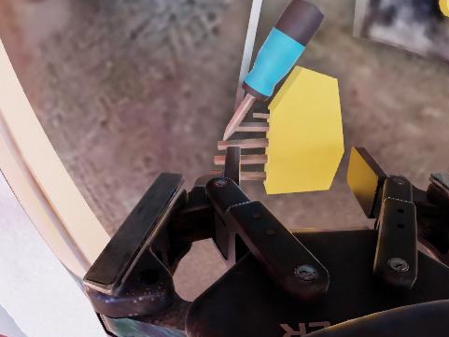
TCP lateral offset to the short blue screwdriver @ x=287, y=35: left 0.6 centimeters
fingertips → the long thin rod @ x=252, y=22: 7.8 centimeters
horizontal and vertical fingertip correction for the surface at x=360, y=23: right 3.6 centimeters / up 7.4 centimeters
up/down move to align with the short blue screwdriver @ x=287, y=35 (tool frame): up 6.5 centimeters
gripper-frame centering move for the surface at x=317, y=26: right 1.0 centimeters / up 7.0 centimeters
